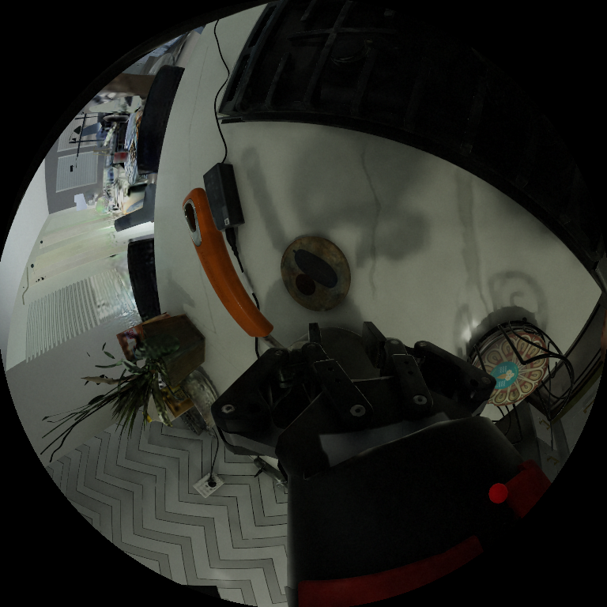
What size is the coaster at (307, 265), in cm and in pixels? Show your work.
Actual size: about 9.8 cm
Edge pixels: (315, 236), (315, 311)
Size in pixels = 311 - 236 = 75 px
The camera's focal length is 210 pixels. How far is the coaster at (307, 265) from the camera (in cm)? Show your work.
Distance from the camera = focal length * actual size / size in pixels = 210 * 9.8 / 75 = 27.4 cm
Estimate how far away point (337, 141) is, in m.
0.191
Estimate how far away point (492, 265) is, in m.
0.151
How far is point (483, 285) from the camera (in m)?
0.163
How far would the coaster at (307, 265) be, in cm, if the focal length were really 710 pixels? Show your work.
Distance from the camera = focal length * actual size / size in pixels = 710 * 9.8 / 75 = 92.8 cm
